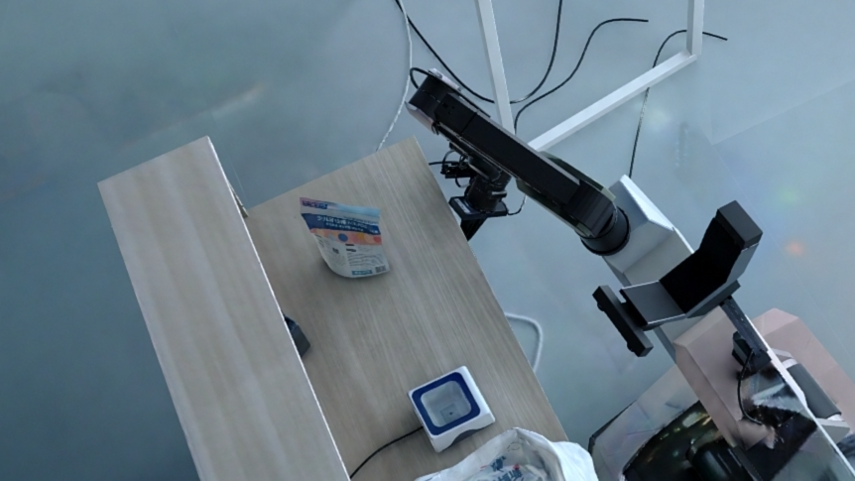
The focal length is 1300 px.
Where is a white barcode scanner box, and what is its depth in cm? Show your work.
Pixel: (465, 414)
Edges: (421, 423), (480, 392)
Apparent span = sqrt((480 - 421)^2 + (423 - 392)^2) = 67 px
True span: about 10.9 cm
Depth = focal length * true span / apparent span = 1300 * 10.9 / 67 = 211.5 cm
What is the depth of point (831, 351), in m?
2.92
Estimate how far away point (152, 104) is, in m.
3.43
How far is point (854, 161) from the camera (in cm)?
314.4
